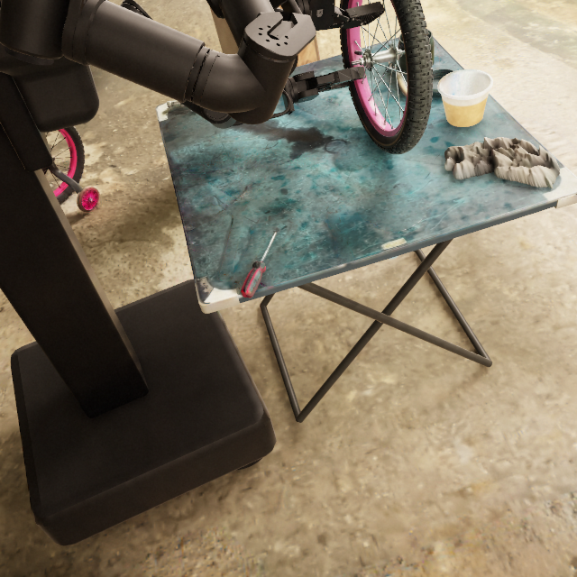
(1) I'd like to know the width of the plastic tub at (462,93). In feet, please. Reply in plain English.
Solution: The plastic tub at (462,93) is approximately 0.3 ft in width.
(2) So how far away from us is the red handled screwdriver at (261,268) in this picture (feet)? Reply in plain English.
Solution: The camera depth at the red handled screwdriver at (261,268) is 4.0 ft.
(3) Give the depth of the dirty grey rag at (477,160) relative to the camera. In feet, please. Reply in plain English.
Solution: In camera coordinates, the dirty grey rag at (477,160) has a depth of 4.3 ft.
